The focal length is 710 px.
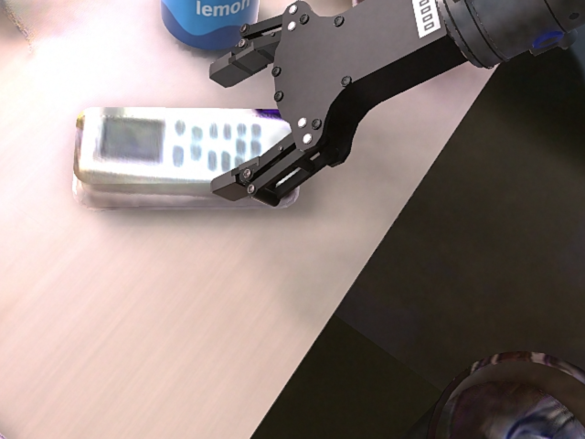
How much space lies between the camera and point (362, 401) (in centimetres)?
113.6

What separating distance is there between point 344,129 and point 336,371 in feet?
2.769

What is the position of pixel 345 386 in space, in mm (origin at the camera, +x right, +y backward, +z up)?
(85, -1144, -269)

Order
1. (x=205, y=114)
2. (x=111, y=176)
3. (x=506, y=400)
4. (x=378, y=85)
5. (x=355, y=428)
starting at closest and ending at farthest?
(x=378, y=85) → (x=111, y=176) → (x=205, y=114) → (x=506, y=400) → (x=355, y=428)

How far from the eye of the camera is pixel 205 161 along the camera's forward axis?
41.2 cm

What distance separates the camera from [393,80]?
340 millimetres

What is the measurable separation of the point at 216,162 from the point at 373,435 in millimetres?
814

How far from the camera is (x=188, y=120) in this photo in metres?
0.423

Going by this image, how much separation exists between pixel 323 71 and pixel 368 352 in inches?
34.63

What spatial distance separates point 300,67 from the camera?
364 mm

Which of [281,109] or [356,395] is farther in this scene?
[356,395]

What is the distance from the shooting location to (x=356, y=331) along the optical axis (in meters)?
1.188

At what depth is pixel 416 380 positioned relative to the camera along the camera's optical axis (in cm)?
116.4

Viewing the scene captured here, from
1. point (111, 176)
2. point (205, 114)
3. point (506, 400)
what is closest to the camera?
point (111, 176)

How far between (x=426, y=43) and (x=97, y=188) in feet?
0.665

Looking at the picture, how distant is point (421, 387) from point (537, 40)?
3.043 ft

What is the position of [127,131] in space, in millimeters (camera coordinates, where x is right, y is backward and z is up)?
(-97, -414, 52)

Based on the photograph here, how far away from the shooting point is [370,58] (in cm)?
33.5

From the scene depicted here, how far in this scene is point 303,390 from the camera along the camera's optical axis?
3.713ft

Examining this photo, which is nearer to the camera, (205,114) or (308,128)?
(308,128)

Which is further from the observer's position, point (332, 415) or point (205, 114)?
point (332, 415)

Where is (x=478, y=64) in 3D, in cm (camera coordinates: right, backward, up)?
(8.5, -32.5, 7.1)

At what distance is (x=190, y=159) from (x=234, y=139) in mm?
30
